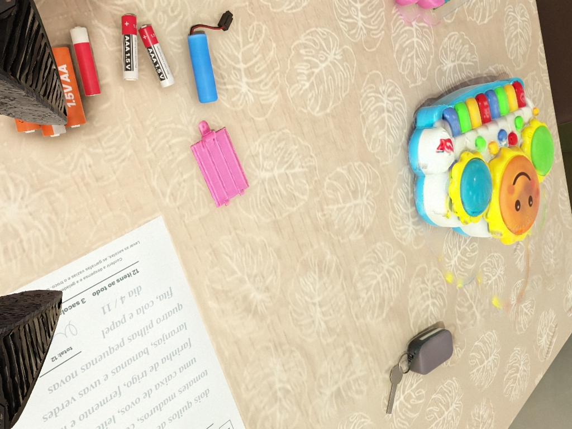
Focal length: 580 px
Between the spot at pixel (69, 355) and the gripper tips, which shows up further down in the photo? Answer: The spot at pixel (69, 355).
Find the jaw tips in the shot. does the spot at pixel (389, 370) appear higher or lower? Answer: Lower.
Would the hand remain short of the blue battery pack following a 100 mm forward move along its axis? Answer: Yes.
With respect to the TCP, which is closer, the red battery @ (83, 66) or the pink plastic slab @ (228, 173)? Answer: red battery
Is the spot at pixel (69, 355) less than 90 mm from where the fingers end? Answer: No.
